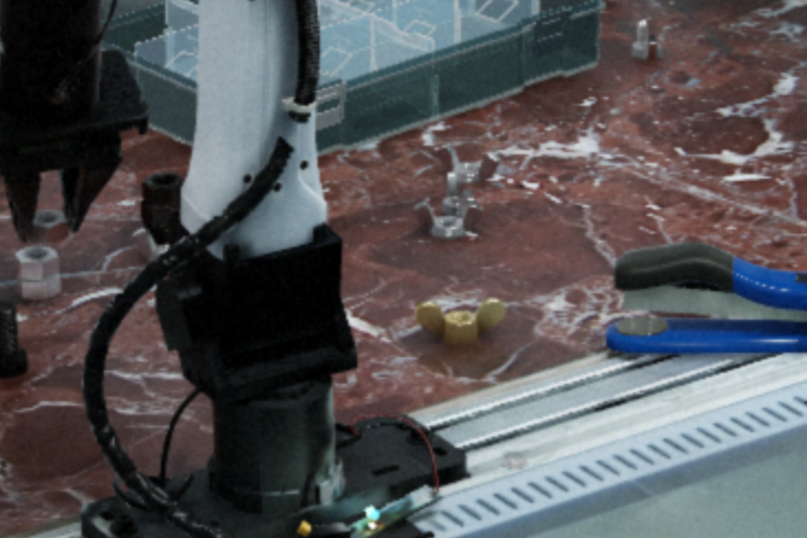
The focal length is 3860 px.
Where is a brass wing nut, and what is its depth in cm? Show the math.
Position in the image: (468, 334)
Endpoints: (421, 325), (500, 320)
Size in pixels = sqrt((500 - 421)**2 + (325 - 320)**2) = 79 px
Actual size ~ 4.5 cm
Depth = focal length * actual size / size in pixels = 3860 * 4.5 / 79 = 219.9 cm
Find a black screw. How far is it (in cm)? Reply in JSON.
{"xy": [1, 329], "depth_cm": 216.2}
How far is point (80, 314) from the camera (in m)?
2.246
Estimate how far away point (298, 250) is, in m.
1.951
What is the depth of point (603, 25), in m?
2.646
